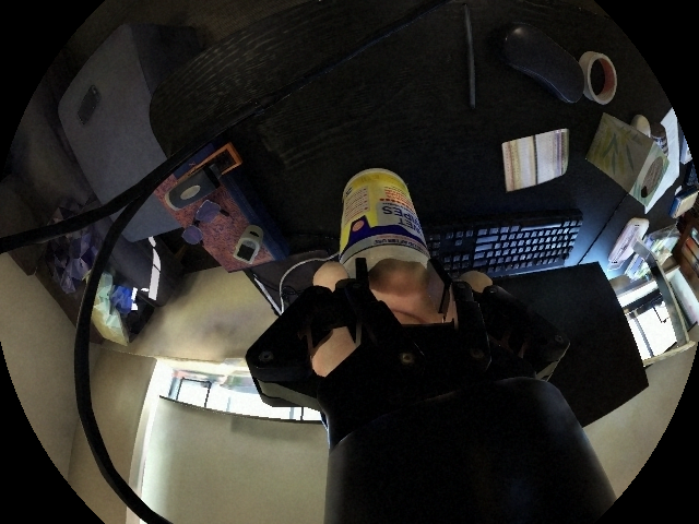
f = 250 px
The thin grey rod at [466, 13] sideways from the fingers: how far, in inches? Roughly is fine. 5 in right
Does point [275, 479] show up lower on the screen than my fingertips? yes
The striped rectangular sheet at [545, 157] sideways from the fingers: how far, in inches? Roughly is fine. 12 in right
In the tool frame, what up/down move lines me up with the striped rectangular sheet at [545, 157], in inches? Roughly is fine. 5 in up
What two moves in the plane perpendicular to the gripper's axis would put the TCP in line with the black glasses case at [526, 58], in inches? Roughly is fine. 8 in right and 9 in up
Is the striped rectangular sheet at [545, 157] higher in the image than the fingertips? yes
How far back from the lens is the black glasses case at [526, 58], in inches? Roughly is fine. 7 in
